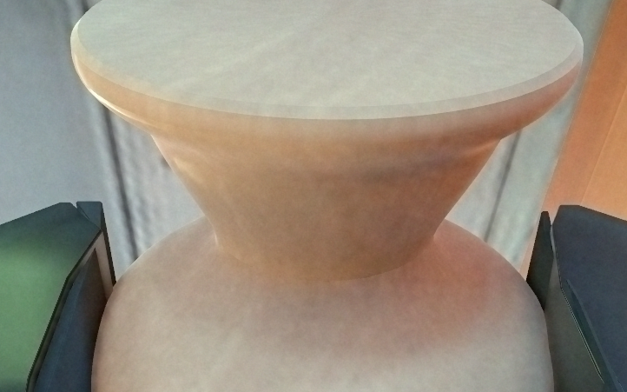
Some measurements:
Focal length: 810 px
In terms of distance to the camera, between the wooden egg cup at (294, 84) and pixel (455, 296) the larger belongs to pixel (455, 296).
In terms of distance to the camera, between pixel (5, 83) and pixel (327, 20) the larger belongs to pixel (5, 83).
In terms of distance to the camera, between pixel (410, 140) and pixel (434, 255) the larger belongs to pixel (434, 255).
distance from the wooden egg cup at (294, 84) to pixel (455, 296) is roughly 3.0 cm
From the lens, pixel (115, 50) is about 5.9 cm away.
